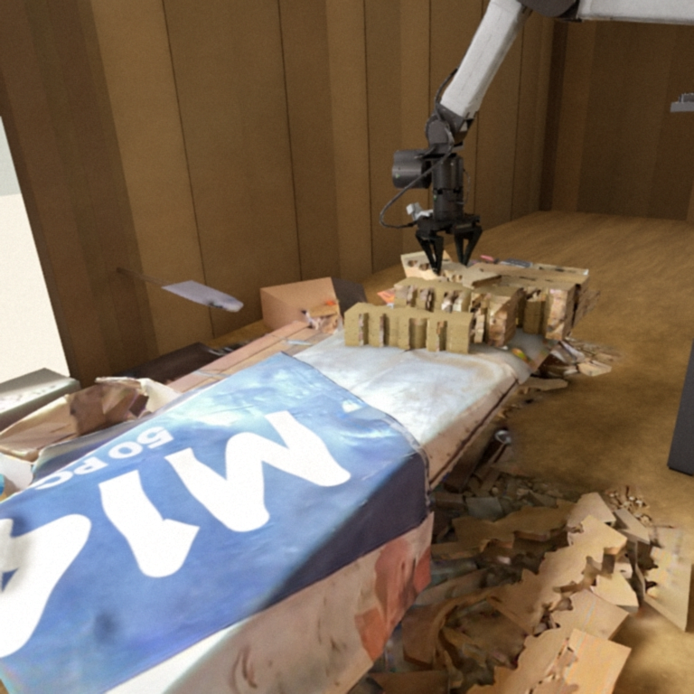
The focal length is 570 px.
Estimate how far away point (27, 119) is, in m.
1.230
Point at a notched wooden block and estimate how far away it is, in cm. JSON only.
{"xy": [459, 289], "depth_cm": 105.9}
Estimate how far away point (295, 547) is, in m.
0.590
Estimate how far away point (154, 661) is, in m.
0.460
